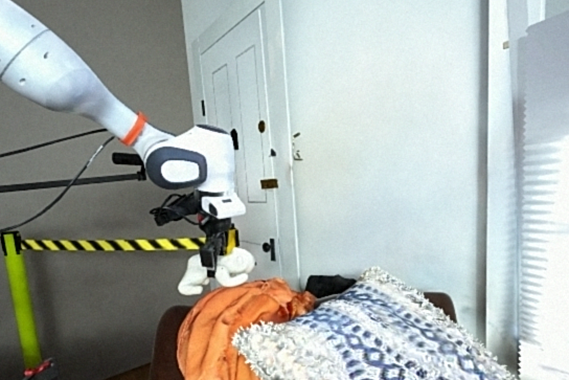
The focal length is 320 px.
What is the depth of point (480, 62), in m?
0.90
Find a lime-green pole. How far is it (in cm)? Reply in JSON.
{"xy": [30, 357], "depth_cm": 160.0}
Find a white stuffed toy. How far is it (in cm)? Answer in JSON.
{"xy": [225, 274], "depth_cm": 78.1}
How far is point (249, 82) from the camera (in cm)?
176.5
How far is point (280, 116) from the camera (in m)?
1.58
